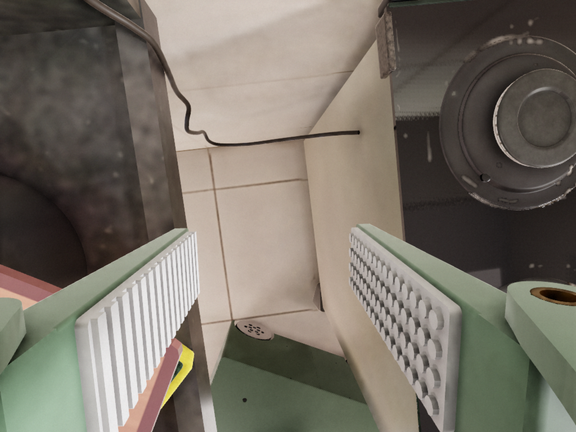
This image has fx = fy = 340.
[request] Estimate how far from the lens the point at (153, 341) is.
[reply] About 7 centimetres
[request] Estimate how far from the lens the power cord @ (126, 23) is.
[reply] About 25 centimetres
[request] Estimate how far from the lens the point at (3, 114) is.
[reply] About 28 centimetres
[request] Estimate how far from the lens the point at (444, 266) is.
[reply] About 7 centimetres
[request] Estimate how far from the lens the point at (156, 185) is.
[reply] About 28 centimetres
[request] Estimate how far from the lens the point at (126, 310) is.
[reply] About 6 centimetres
